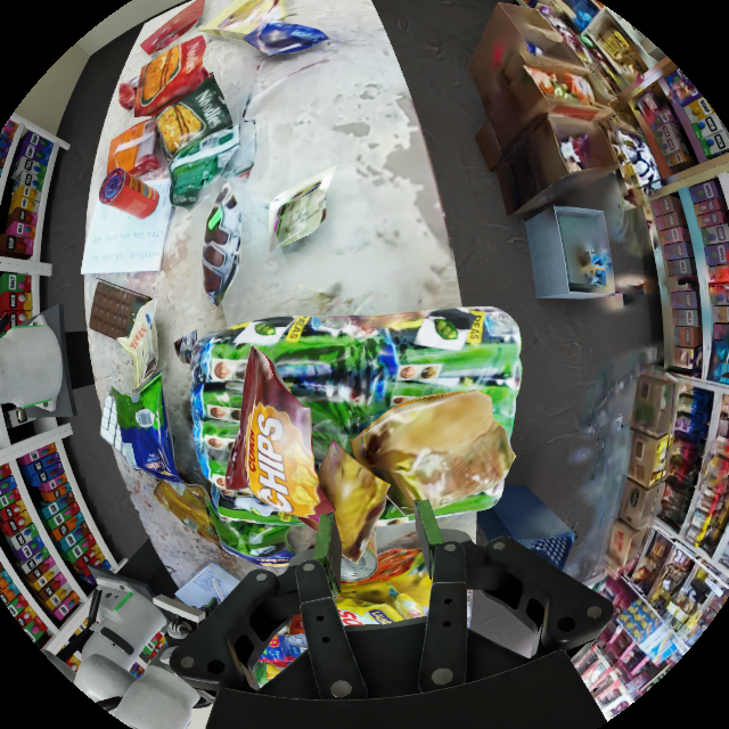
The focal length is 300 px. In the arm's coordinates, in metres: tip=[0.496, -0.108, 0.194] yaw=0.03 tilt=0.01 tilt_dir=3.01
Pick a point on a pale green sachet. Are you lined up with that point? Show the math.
Pale green sachet: at (291, 207)
Where the gripper would land: (370, 450)
Error right in the image ≈ -0.052 m
Error up in the image ≈ 0.253 m
Image right, in the arm's axes = (cos(yaw), sin(yaw)) = (cos(0.03), sin(0.03)) = (1.000, 0.030)
Image up, in the arm's axes = (-sin(yaw), cos(yaw)) = (-0.030, 1.000)
Move = error right × image right + error up × image up = -0.052 × (1.000, 0.030) + 0.253 × (-0.030, 1.000) = (-0.060, 0.251) m
New position = tip + move = (0.496, -0.108) + (-0.060, 0.251) = (0.436, 0.143) m
Distance to move = √((-0.060)² + 0.251²) = 0.258 m
Lined up (within 0.02 m)? 0.258 ≥ 0.02, so no
